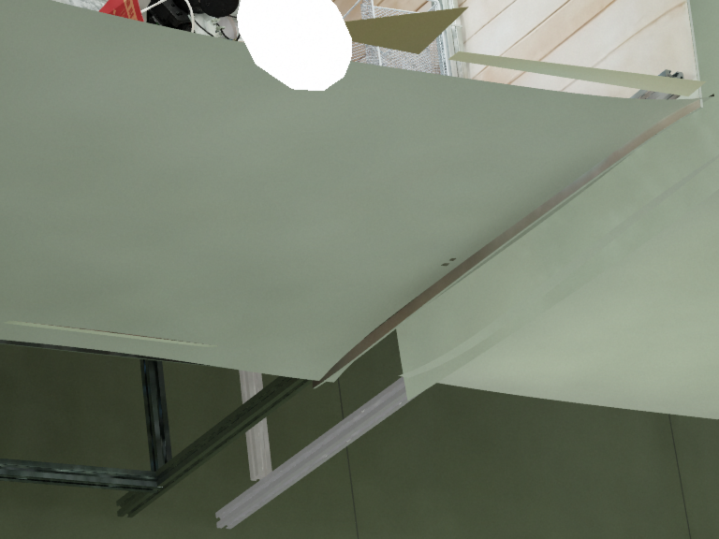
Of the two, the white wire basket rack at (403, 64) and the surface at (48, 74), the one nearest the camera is the surface at (48, 74).
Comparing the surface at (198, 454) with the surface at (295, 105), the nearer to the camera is the surface at (295, 105).
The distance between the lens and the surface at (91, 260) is four hundred fourteen centimetres.
